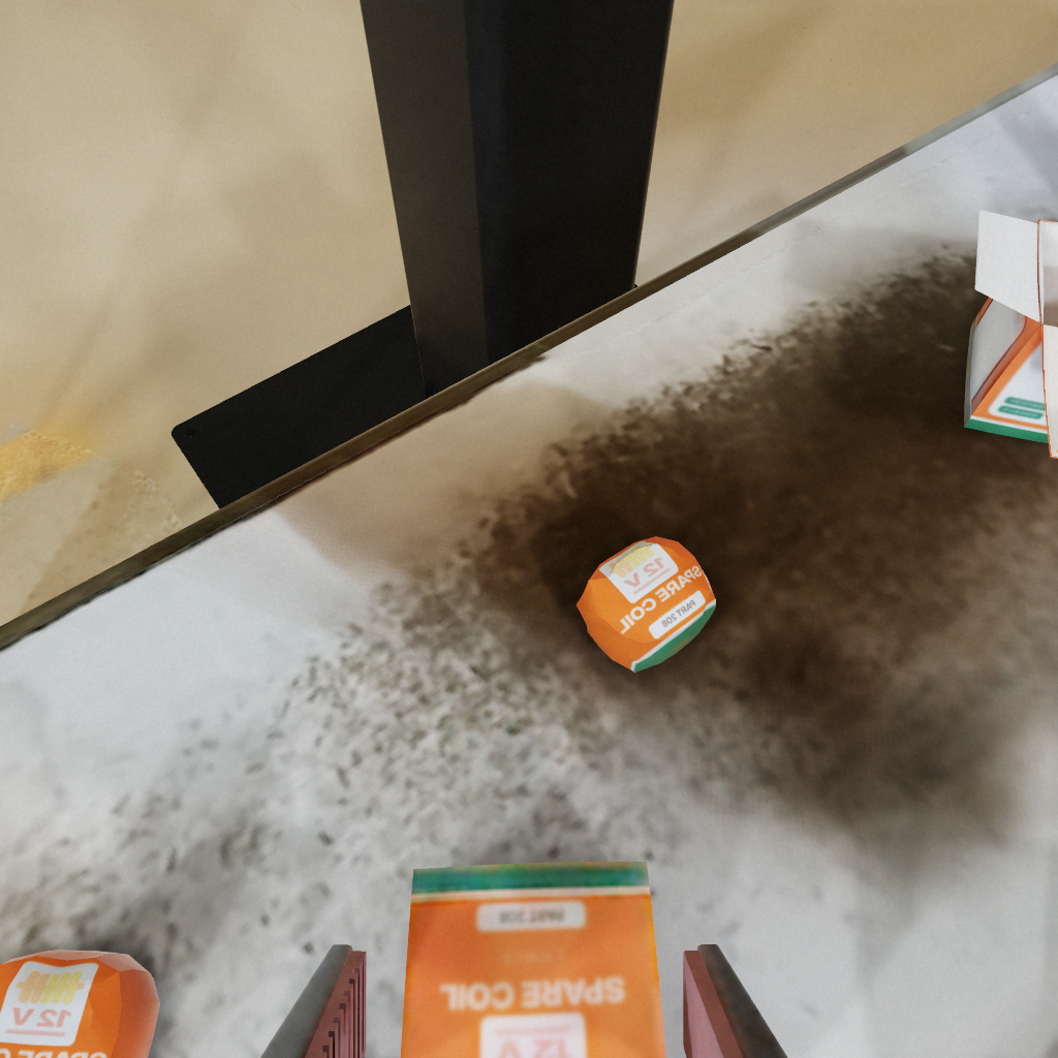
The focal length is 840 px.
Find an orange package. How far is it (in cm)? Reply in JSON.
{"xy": [652, 579], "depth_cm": 22.7}
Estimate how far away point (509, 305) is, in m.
0.58
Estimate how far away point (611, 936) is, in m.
0.16
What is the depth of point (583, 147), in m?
0.51
